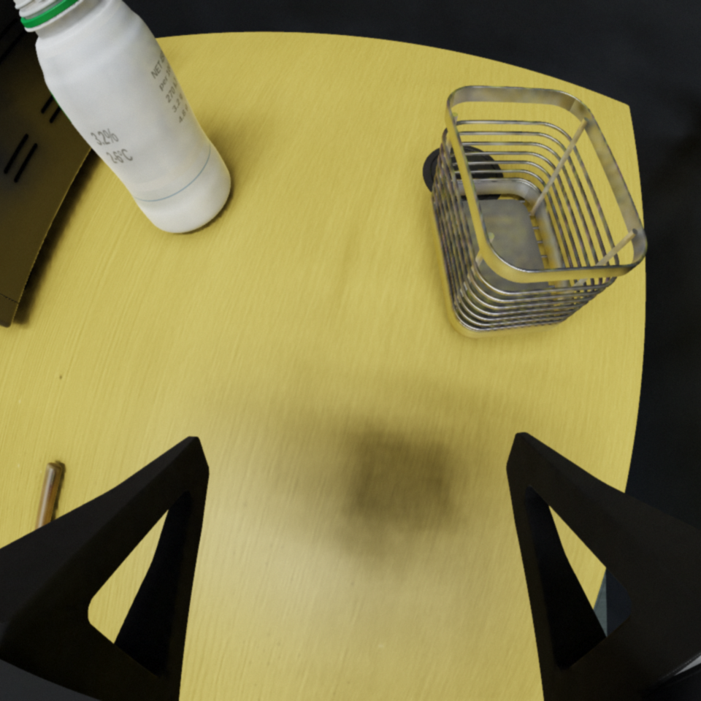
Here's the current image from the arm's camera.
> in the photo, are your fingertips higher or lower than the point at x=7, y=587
higher
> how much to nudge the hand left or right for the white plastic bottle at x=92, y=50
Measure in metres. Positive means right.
-0.112
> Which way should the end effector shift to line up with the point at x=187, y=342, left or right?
left
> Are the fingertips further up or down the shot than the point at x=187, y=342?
down
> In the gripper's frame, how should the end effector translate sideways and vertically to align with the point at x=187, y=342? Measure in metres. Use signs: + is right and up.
[-0.106, -0.045]
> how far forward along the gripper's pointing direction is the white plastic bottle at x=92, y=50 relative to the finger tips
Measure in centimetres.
9.2
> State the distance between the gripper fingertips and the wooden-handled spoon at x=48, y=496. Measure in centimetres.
24.8
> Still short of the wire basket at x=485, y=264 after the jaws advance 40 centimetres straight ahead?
nope
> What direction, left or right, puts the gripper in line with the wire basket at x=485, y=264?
right
